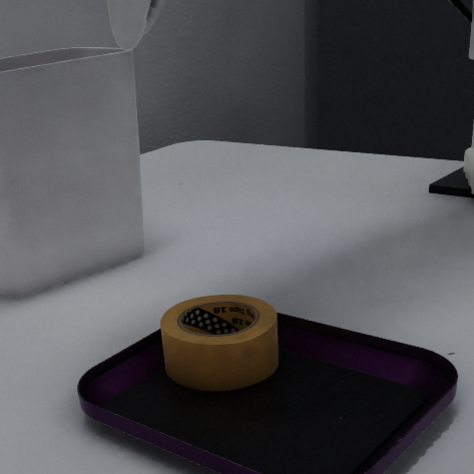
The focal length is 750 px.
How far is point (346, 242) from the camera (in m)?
0.388
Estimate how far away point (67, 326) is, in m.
0.325
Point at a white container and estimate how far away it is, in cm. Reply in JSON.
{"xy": [25, 147], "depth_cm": 33.4}
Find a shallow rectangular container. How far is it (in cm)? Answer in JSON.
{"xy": [284, 449], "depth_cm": 22.3}
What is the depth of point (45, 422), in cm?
25.5
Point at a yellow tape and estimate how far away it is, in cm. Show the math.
Position in the image: (218, 333)
Endpoints: (162, 344), (277, 341)
Size in pixels = √((277 − 162)² + (344 − 341)²) = 115 px
Real size ≈ 4.0 cm
Depth = focal length × real size ÷ size in pixels = 750 × 4.0 ÷ 115 = 26.1 cm
